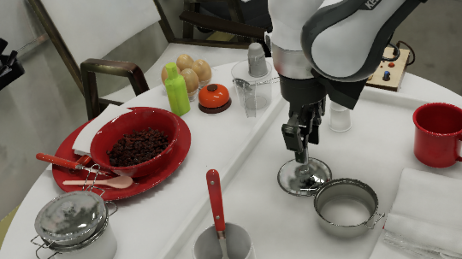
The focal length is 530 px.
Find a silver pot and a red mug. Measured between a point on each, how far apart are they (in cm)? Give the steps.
Silver pot: at (334, 205), depth ≈ 85.8 cm
Red mug: at (429, 121), depth ≈ 94.4 cm
Difference across the image ≈ 22.4 cm
Depth difference = 94.4 - 85.8 = 8.6 cm
Straight-line distance = √(difference across the image² + depth difference²) = √(22.4² + 8.6²) = 24.0 cm
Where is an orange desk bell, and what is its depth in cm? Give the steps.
Position in the image: (214, 103)
Opposite edges: (198, 98), (230, 98)
Size in the image = 230 - 198 = 32 px
Real size ≈ 6.7 cm
Depth = focal length × real size / size in the image = 530 × 6.7 / 32 = 111.0 cm
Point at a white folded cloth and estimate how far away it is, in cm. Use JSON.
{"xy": [449, 212], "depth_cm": 80.0}
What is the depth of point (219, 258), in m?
0.763
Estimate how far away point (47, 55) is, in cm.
178.3
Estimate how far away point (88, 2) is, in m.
1.784
